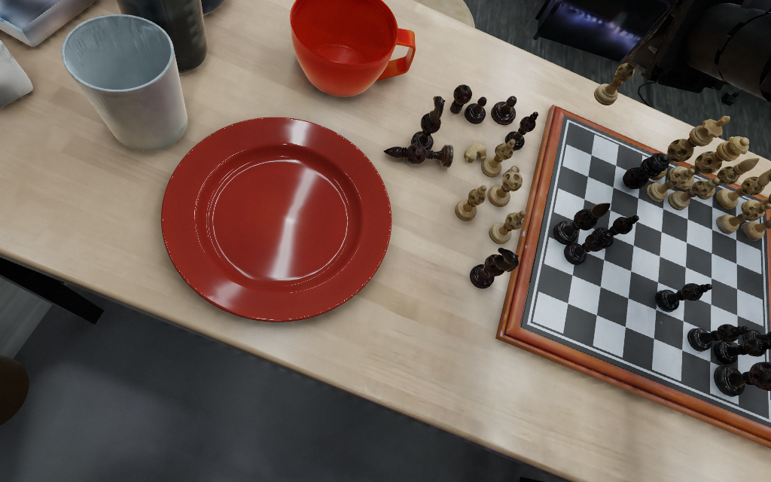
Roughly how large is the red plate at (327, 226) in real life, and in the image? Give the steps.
Actual size: about 25.5 cm
Opposite edges: (161, 219), (391, 219)
Size in pixels = 391 - 161 = 230 px
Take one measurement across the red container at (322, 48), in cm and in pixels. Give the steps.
Actual size: about 16.2 cm
Opposite edges: (293, 48), (415, 48)
Size in pixels = 415 - 293 = 122 px
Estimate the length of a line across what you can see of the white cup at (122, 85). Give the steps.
Actual size: about 9.9 cm
Opposite edges: (94, 107), (173, 49)
Size in pixels = sqrt((173 - 94)^2 + (107 - 49)^2) = 98 px
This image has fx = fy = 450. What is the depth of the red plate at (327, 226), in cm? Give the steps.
Depth = focal length * actual size / size in pixels = 450 * 25.5 / 230 = 49.9 cm
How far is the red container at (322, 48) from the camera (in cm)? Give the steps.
Depth = focal length * actual size / size in pixels = 450 * 16.2 / 122 = 59.8 cm
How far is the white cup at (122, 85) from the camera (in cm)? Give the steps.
Depth = focal length * actual size / size in pixels = 450 * 9.9 / 98 = 45.5 cm
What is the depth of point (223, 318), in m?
0.48
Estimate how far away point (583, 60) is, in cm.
222.8
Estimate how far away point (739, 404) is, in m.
0.55
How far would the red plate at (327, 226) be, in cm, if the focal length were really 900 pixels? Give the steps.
Depth = focal length * actual size / size in pixels = 900 * 25.5 / 230 = 99.8 cm
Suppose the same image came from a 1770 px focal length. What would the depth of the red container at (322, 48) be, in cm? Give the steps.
Depth = focal length * actual size / size in pixels = 1770 * 16.2 / 122 = 235.0 cm
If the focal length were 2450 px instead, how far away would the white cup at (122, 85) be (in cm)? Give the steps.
Depth = focal length * actual size / size in pixels = 2450 * 9.9 / 98 = 247.5 cm
